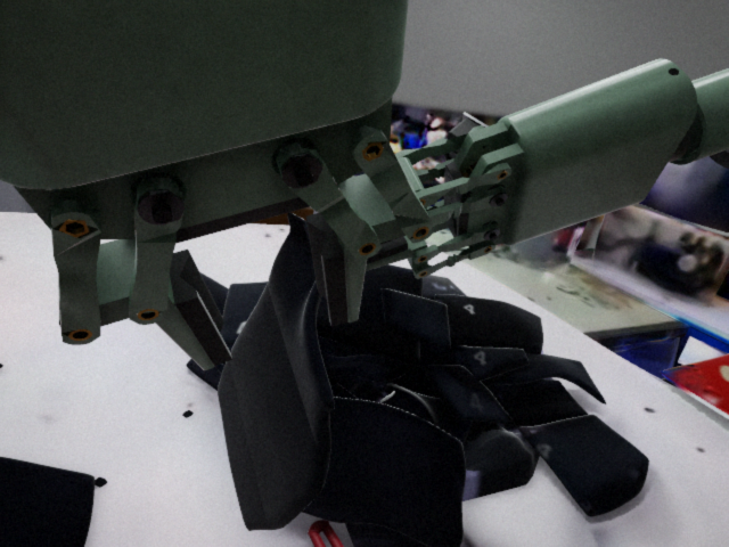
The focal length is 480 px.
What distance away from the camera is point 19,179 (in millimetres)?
94

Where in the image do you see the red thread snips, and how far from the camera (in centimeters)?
[318,529], 48.5 centimeters

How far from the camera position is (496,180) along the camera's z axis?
24.8 centimetres

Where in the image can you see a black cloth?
(612, 460)

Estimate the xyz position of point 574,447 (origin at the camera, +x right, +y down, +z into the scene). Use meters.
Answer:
(0.298, 0.246, 0.677)

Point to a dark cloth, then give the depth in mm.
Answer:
(256, 400), 339 mm

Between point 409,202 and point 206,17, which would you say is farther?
point 409,202

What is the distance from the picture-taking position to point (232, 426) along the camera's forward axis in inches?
15.24

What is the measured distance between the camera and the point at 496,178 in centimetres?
24.6

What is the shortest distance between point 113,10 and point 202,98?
0.067ft

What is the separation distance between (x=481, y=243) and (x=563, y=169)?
72mm

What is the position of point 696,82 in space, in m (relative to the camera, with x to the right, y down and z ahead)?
(0.195, -0.112, 0.280)

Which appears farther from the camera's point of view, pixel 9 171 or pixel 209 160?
pixel 209 160

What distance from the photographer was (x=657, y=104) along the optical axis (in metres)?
0.243

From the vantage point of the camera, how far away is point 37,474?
460 mm

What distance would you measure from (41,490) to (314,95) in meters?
0.514

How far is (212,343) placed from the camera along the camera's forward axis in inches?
7.15

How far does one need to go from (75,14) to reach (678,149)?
308 mm

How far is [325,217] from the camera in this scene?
140mm

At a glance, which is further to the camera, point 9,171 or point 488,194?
point 488,194
